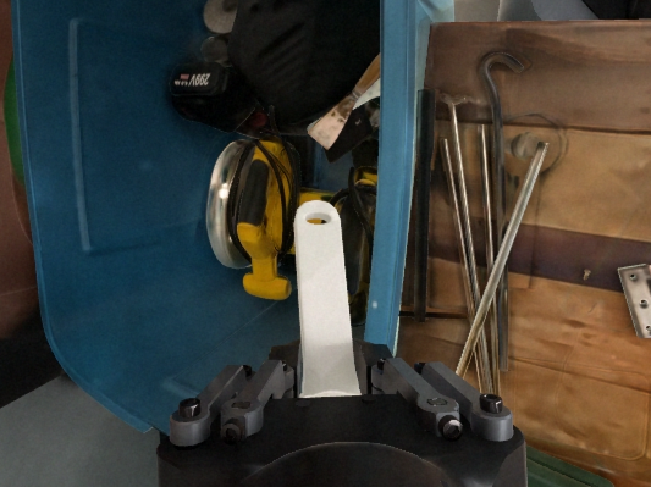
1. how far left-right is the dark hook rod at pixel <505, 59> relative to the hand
16.6cm right.
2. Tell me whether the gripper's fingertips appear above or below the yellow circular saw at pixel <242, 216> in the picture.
Below.
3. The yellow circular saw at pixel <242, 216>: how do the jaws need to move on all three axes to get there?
10.7cm left / 6.0cm up / 38.6cm forward.
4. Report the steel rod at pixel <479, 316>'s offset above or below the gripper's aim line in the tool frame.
3.4cm down.
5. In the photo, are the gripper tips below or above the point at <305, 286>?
Below.
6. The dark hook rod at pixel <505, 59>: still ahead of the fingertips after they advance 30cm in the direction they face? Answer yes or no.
No.
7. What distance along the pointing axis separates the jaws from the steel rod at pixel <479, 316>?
Roughly 19.8cm.
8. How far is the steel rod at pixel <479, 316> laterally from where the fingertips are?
15.4cm right.
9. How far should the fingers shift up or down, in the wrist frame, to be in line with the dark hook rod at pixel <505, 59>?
20.6cm up.
